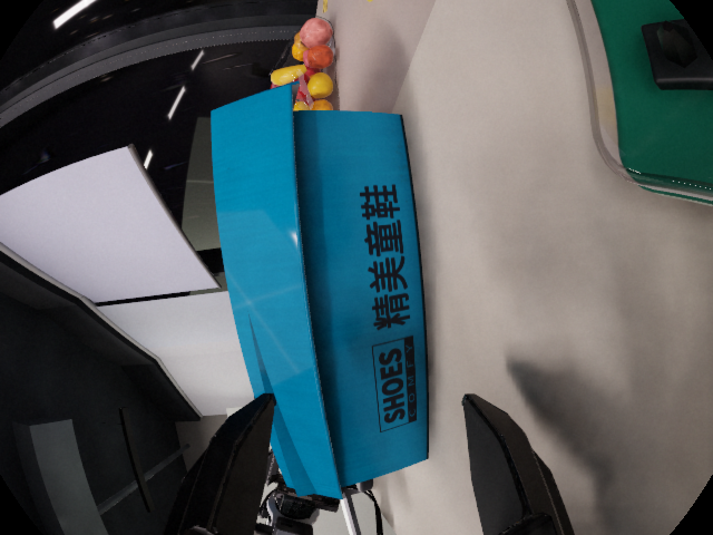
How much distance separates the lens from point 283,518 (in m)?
0.22

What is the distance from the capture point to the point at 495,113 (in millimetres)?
83

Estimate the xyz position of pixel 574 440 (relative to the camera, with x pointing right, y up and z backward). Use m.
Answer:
(0.070, -0.055, -0.060)

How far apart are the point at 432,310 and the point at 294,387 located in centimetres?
8.3

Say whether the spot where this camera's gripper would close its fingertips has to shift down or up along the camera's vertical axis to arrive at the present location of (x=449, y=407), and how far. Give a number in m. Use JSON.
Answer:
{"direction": "down", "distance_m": 0.029}

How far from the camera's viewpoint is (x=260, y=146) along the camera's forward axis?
4.67 inches

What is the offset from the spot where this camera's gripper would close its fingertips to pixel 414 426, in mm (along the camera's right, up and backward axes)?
(34, -53, -69)

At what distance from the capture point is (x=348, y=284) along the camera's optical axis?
14.3 cm

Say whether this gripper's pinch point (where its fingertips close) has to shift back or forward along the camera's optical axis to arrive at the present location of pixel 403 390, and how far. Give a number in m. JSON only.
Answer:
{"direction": "forward", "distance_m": 0.065}

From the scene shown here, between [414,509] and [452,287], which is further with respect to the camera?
[414,509]

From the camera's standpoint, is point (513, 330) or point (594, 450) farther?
point (513, 330)

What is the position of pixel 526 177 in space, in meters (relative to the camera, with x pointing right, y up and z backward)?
(0.055, 0.029, -0.077)

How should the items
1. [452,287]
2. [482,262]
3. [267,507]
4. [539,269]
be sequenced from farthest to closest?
[267,507] → [452,287] → [482,262] → [539,269]

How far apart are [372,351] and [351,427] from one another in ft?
0.16

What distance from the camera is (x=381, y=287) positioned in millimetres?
149

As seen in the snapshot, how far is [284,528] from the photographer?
0.20m

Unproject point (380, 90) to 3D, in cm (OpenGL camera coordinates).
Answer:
(1.7, 12.7, -17.6)

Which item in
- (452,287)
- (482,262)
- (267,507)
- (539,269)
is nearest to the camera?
(539,269)

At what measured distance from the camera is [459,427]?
129 mm

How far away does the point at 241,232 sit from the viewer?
0.12 m

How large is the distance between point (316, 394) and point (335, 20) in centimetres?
38.4

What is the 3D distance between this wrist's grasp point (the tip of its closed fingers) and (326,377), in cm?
5.5

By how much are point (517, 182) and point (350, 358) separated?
11.5 cm

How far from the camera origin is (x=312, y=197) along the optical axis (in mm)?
137

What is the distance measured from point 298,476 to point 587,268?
0.595 feet

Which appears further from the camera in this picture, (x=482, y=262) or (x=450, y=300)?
(x=450, y=300)

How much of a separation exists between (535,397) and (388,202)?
11.6 centimetres
